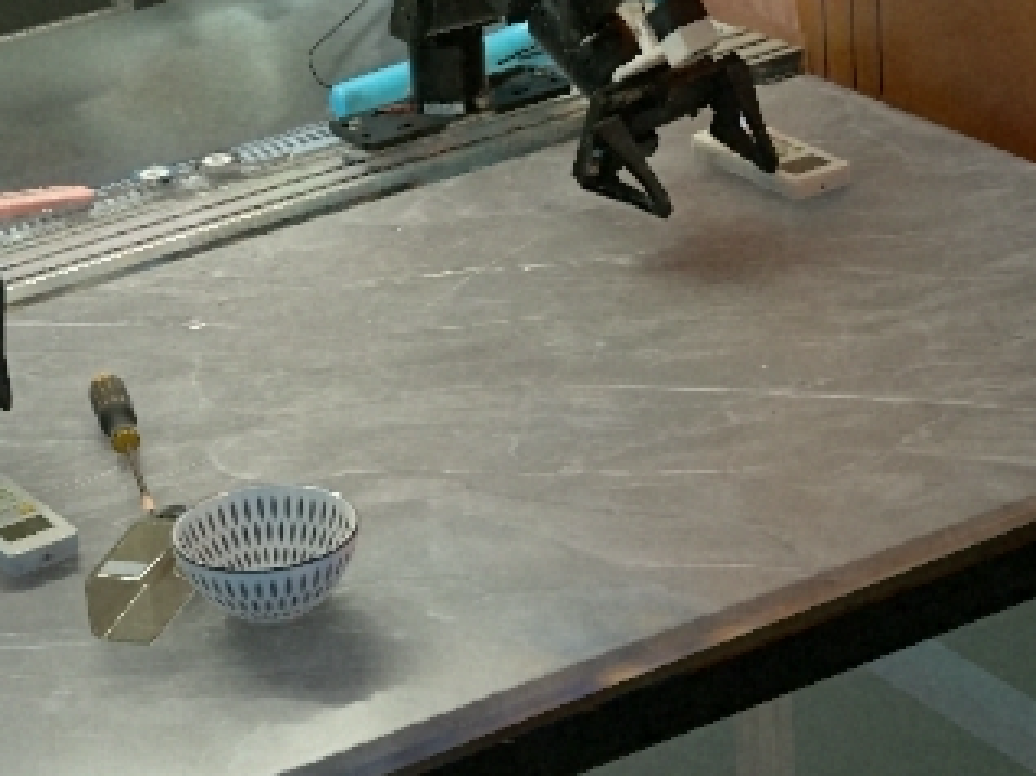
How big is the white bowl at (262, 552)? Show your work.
Real size ≈ 10.4 cm
Opposite edges: (176, 554), (351, 554)
Size in pixels = 351 - 176 = 175 px
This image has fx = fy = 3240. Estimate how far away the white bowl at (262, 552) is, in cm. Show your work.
Distance from the camera = focal length × real size / size in pixels = 3240 × 10.4 / 175 = 192.5 cm
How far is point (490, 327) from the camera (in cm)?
231.7
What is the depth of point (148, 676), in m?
1.929
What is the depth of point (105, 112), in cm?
280.1
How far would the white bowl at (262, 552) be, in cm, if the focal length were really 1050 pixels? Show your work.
Distance from the camera = focal length × real size / size in pixels = 1050 × 10.4 / 175 = 62.4 cm
